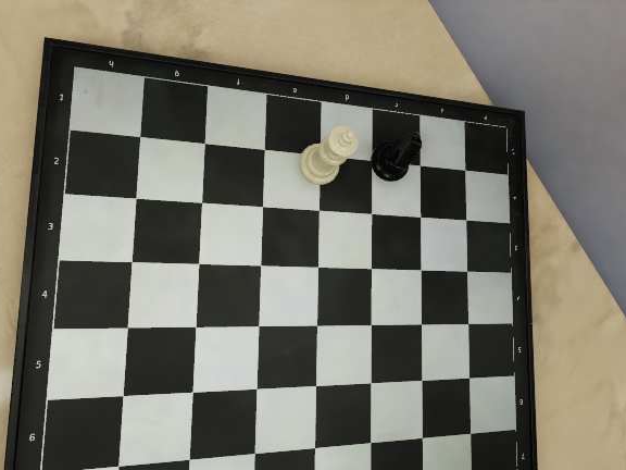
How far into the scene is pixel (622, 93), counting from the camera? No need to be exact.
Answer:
About 0.30 meters.
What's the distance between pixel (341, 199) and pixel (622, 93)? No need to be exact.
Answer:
About 0.21 meters.
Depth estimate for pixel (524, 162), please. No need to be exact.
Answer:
About 0.33 meters.
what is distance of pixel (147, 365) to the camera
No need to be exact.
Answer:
About 0.25 meters.
